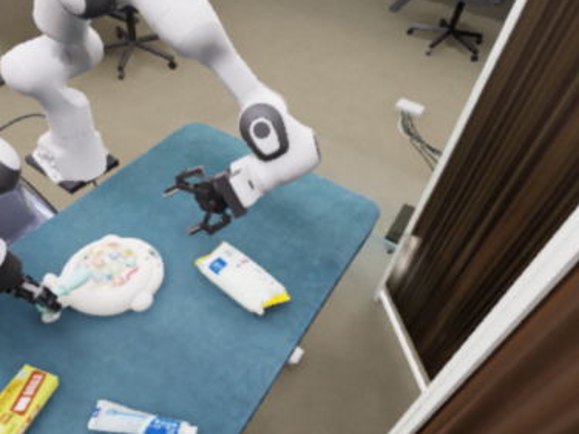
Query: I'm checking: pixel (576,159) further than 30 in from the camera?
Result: Yes.
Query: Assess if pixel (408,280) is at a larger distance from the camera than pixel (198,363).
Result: Yes.
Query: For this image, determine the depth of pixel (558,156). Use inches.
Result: 41.6 in.
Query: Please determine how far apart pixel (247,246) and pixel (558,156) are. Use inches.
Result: 29.3 in.
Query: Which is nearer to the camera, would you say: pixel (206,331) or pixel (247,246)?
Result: Pixel (206,331).
